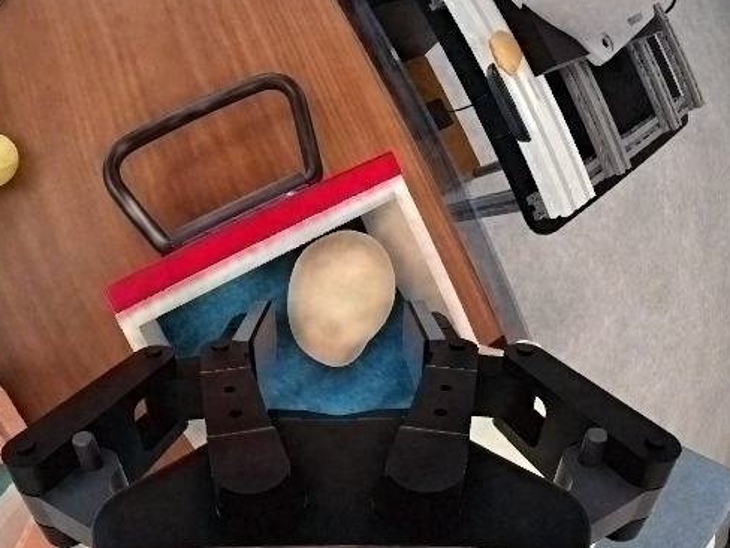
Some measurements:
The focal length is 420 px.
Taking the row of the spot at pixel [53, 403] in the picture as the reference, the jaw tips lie above it.
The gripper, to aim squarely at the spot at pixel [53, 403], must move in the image down.
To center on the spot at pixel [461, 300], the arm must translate right.
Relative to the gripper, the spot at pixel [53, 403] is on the left.
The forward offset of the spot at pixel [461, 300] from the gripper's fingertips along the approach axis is 9 centimetres.
